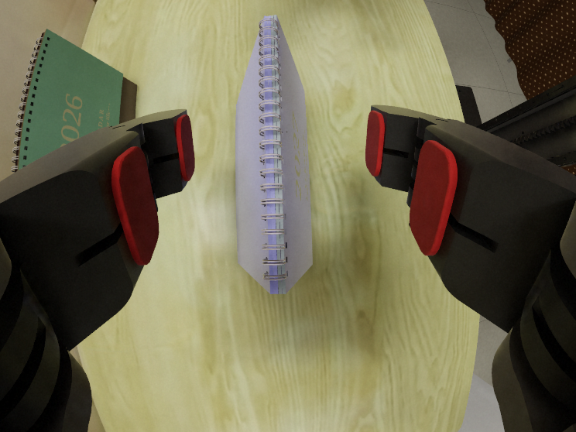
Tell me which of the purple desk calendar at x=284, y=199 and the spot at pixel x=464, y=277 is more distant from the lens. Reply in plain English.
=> I'd go with the purple desk calendar at x=284, y=199.
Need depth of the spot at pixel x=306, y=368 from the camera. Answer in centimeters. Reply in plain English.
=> Looks like 31.4 cm.
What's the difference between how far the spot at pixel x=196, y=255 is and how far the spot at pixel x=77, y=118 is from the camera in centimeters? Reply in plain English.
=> Approximately 9.8 cm.
